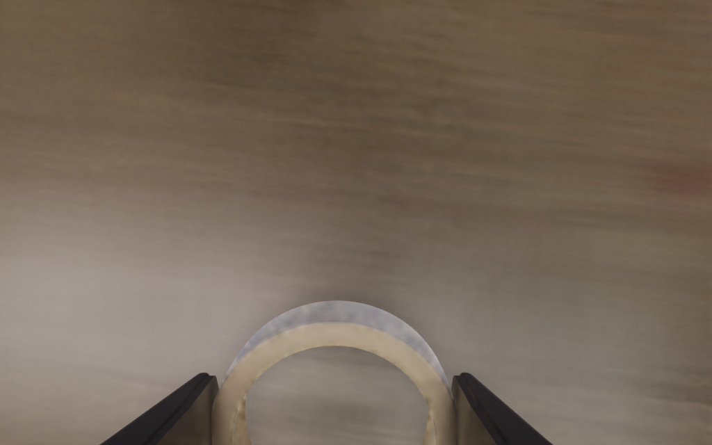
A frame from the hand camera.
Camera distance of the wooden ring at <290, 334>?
Close to 12cm.
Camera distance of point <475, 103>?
Close to 16cm.
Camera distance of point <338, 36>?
Close to 16cm.
